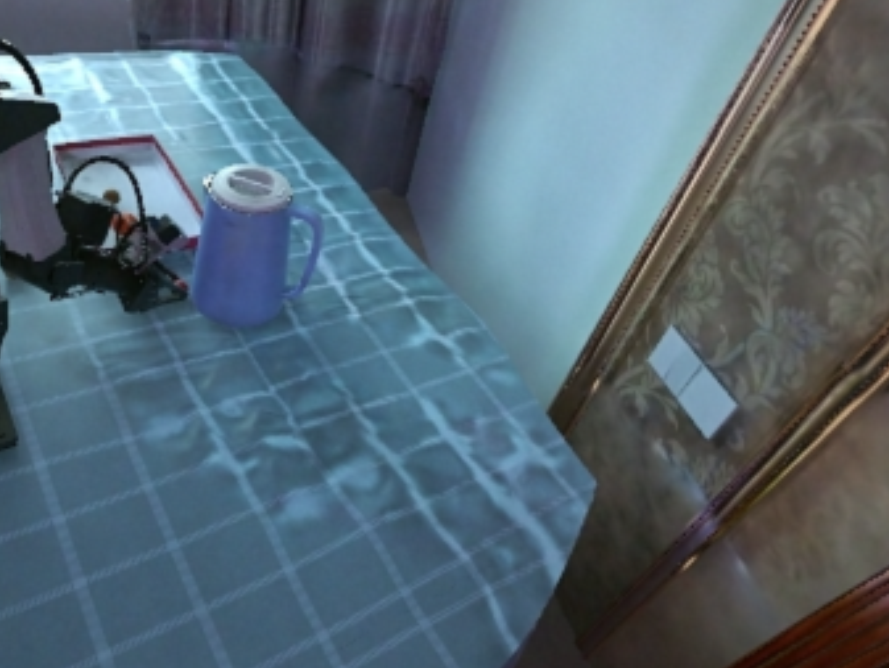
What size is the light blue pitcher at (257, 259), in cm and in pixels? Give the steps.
Real size ~ 25.2 cm
Endpoints: (249, 327), (268, 166)
Size in pixels = sqrt((268 - 249)**2 + (327 - 166)**2) = 162 px
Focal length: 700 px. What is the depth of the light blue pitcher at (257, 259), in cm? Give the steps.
Distance = focal length * real size / size in pixels = 700 * 25.2 / 162 = 108.9 cm
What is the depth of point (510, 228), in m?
1.74
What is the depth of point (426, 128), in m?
2.35
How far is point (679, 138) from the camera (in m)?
1.14
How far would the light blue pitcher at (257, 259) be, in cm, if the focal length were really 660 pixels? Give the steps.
Distance = focal length * real size / size in pixels = 660 * 25.2 / 162 = 102.7 cm
